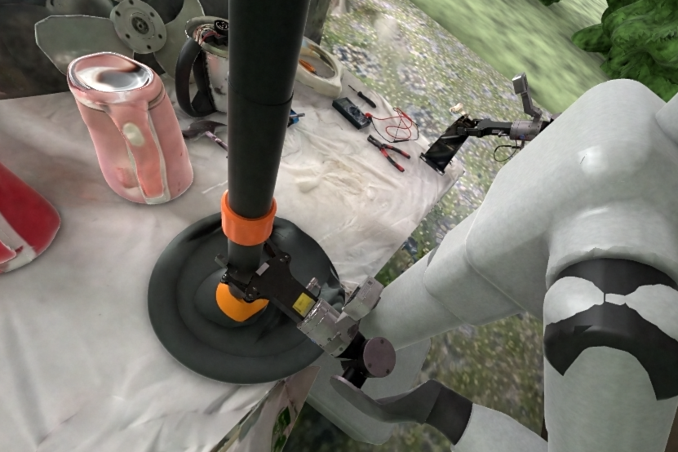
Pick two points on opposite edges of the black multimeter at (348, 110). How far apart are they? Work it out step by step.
Physical span ≈ 14.0 cm
Opposite edges: (337, 99), (366, 126)
Apparent span = √((366 - 337)² + (126 - 99)²) = 40 px
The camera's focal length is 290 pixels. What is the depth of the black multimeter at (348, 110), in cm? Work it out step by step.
Distance = focal length × physical span / apparent span = 290 × 14.0 / 40 = 101.5 cm
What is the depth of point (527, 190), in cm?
32.9
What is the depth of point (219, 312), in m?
0.55
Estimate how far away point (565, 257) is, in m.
0.26
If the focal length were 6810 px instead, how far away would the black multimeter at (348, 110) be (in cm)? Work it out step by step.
Distance = focal length × physical span / apparent span = 6810 × 14.0 / 40 = 2383.5 cm
